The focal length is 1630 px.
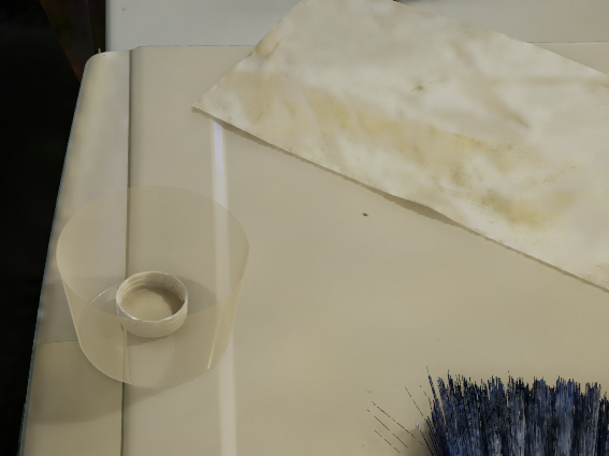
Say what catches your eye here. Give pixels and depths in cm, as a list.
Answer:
- off-white paper sheet (502, 117): 88.7 cm

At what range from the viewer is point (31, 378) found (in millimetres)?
751

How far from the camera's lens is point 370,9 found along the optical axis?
953 millimetres

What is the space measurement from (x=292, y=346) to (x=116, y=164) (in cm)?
15.3

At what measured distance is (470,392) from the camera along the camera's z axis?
71.1 centimetres

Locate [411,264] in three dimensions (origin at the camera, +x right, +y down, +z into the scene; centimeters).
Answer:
(5.3, 1.8, 80.8)

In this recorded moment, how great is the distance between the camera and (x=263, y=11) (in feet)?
3.580

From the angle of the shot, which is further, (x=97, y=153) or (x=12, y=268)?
(x=12, y=268)

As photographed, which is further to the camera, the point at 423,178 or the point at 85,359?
the point at 423,178

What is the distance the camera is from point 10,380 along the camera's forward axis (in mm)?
2056

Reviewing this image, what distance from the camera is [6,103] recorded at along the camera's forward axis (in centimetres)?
243.6

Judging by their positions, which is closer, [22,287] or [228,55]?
[228,55]

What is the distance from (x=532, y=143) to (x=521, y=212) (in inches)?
2.14

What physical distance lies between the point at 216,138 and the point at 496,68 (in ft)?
0.543

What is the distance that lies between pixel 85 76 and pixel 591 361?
12.86 inches

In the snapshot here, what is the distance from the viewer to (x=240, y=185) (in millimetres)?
843

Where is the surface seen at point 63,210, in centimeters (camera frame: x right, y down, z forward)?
(-12.2, -0.9, 82.7)

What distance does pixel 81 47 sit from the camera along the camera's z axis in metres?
2.134
